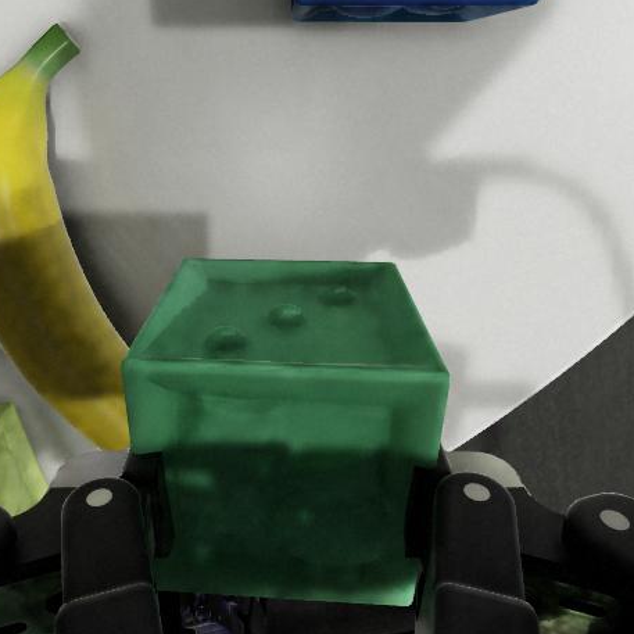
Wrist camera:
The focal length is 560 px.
Q1. which is nearer, point 366,330 or the green block seen at 233,368
A1. The green block seen at 233,368.

Q2. which is nearer, point 469,493 or the yellow banana seen at 32,258
A2. Point 469,493.

Q3. which is nearer, point 518,61 or point 303,519
A3. Point 303,519.

Q4. which is nearer, point 38,14 or point 249,533
A4. Point 249,533.

Q5. For this image, determine the depth of point 13,340.
A5. 18 centimeters.

